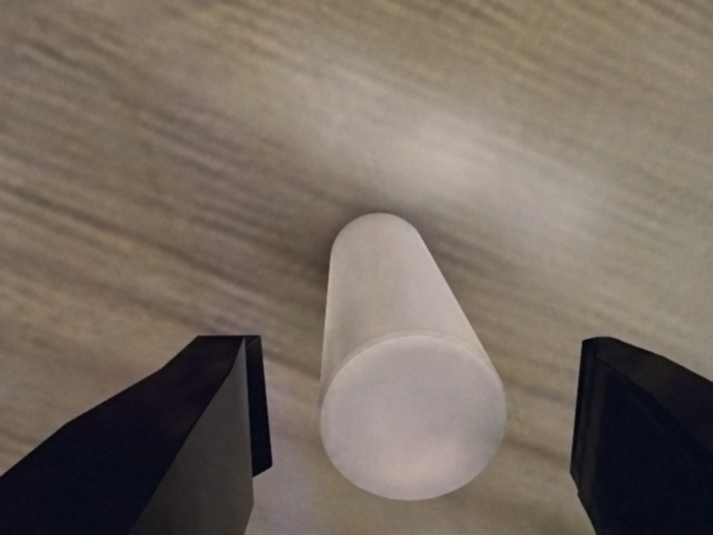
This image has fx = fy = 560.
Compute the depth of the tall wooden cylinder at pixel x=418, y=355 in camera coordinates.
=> roughly 3.2 in
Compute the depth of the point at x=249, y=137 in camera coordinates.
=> roughly 6.3 in
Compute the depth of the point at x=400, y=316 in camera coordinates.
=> roughly 3.4 in
